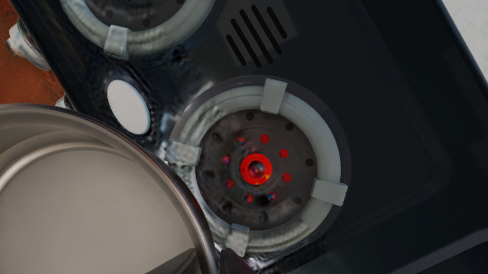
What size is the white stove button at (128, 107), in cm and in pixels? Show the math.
Physical span ≈ 3.0 cm
Edge pixels: (115, 80), (142, 134)
Span in the image = √((142 - 115)² + (134 - 80)²) = 60 px
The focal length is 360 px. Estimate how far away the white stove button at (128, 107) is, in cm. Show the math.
Depth = focal length · physical span / span in the image = 360 · 3.0 / 60 = 18.0 cm
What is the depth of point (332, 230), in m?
0.180
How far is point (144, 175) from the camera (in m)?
0.114
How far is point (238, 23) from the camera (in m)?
0.173
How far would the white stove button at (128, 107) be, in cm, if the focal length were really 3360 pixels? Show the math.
Depth = focal length · physical span / span in the image = 3360 · 3.0 / 60 = 168.0 cm
